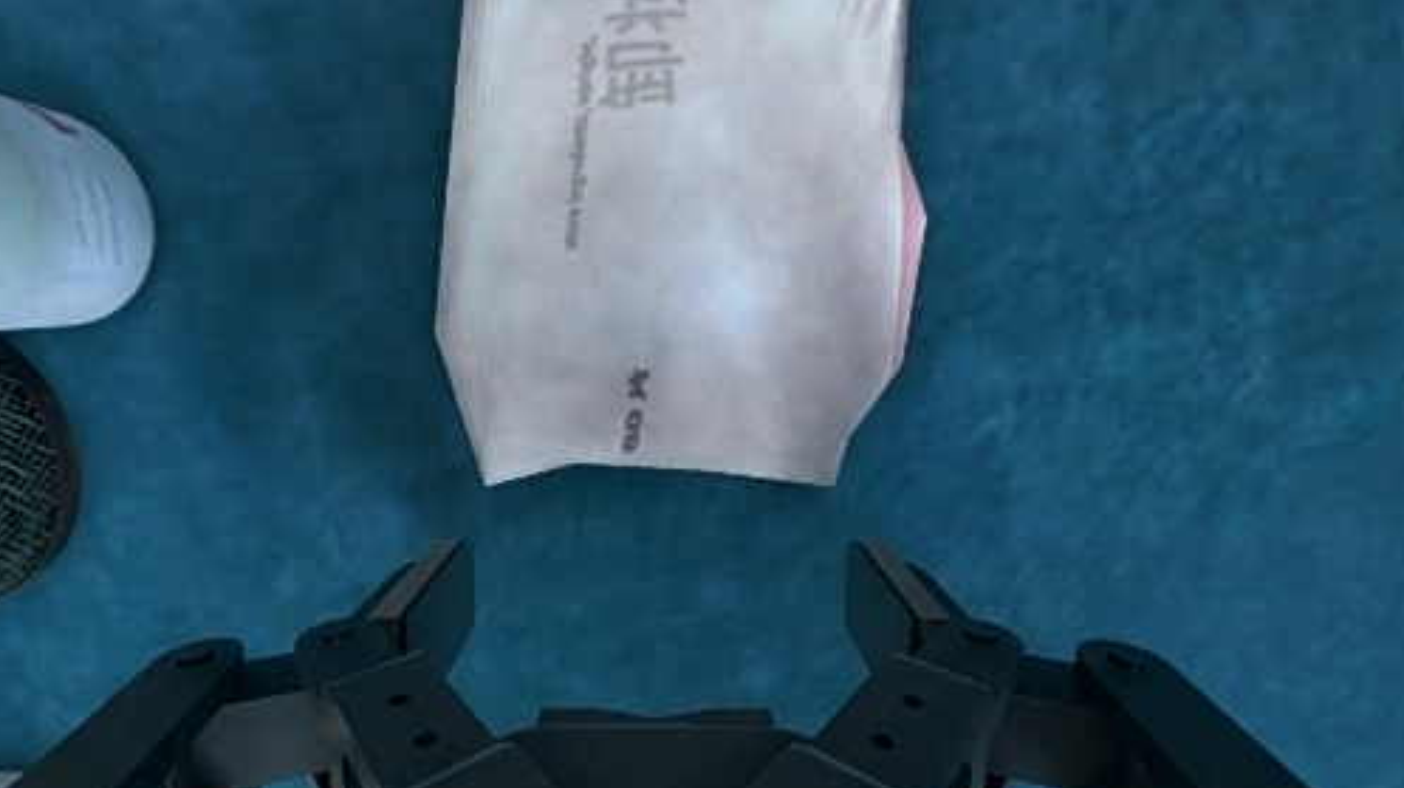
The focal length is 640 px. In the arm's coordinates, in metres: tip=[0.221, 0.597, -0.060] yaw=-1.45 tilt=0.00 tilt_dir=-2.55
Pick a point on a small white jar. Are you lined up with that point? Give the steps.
Small white jar: at (120, 227)
Where the gripper would land: (659, 538)
Error right in the image ≈ -0.122 m
Error up in the image ≈ 0.079 m
Image right, in the arm's axes = (cos(yaw), sin(yaw)) = (cos(-1.45), sin(-1.45)) = (0.121, -0.993)
Image up, in the arm's axes = (-sin(yaw), cos(yaw)) = (0.993, 0.121)
Move = error right * image right + error up * image up = -0.122 * (0.121, -0.993) + 0.079 * (0.993, 0.121) = (0.064, 0.131) m
Goal = tip + move = (0.221, 0.597) + (0.064, 0.131) = (0.285, 0.728) m
Distance to move = sqrt(0.064^2 + 0.131^2) = 0.146 m
Lined up (within 0.02 m)? 0.146 >= 0.02, so no
